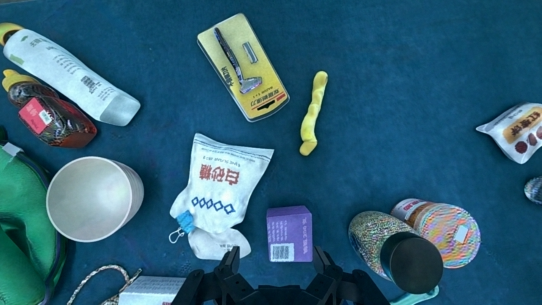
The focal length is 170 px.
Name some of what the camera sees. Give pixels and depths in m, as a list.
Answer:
- white bag (237, 172): 0.252 m
- purple box (295, 228): 0.249 m
- reddish-brown squeeze bottle (37, 104): 0.253 m
- razor (229, 50): 0.287 m
- white bottle (90, 98): 0.246 m

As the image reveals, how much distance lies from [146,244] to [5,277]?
0.162 m

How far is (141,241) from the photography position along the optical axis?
29.1 centimetres

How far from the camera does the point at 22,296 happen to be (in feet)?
0.765

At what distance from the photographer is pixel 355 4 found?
1.056 ft

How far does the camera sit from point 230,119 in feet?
1.003

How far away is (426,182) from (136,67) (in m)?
0.570

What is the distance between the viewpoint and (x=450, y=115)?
0.312 meters

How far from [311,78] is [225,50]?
0.525 ft

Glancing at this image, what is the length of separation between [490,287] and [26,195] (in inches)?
31.11

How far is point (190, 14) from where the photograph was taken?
31.6 cm

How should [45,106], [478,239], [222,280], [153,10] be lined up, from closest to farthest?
[222,280] → [478,239] → [45,106] → [153,10]

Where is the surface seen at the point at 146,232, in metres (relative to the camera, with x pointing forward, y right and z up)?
(0.292, -0.216, -0.140)

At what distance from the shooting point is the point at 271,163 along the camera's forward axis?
0.302m

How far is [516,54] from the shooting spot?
0.321 m

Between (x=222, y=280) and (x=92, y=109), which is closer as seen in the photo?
(x=222, y=280)

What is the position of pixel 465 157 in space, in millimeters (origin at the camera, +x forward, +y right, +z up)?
(308, 356, -10)

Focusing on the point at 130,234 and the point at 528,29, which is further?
the point at 528,29
